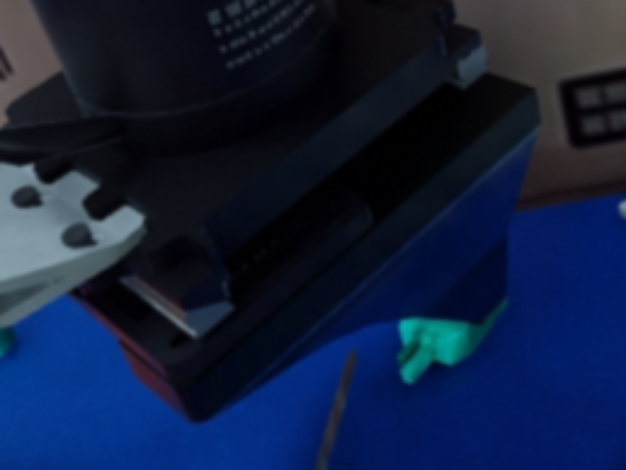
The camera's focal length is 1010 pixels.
1. How far from the camera would you say the surface at (42, 311) is?
38.2cm
2. For the surface at (255, 202) and the surface at (69, 335), whose distance to the camera is larger?
the surface at (69, 335)
3. What's the distance from my viewpoint to the surface at (391, 253)?
20.6cm
4. Estimate how far from the lens the surface at (333, 376) is.
31.4cm
5. What's the camera's distance to the surface at (486, 132)?
21.3cm
